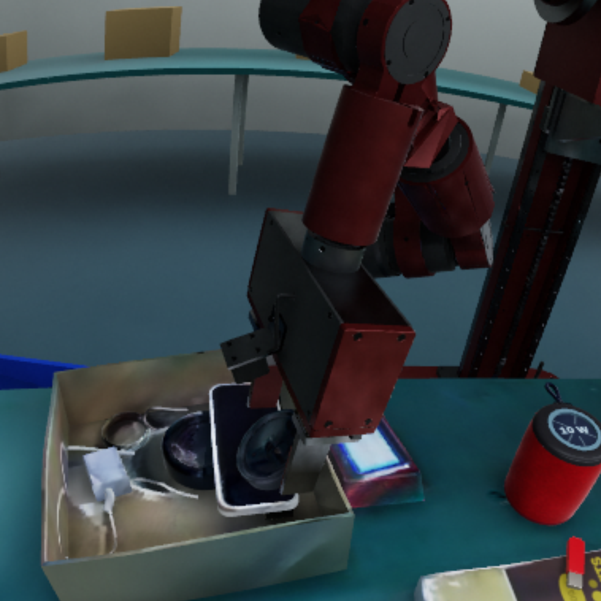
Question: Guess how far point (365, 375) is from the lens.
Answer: 289 millimetres

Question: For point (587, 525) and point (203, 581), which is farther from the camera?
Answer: point (587, 525)

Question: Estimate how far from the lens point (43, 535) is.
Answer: 321 millimetres

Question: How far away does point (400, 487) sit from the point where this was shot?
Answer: 431 millimetres

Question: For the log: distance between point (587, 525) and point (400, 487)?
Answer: 184 millimetres

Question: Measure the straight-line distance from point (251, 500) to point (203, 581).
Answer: 74 millimetres

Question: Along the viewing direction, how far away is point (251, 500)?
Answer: 399 millimetres

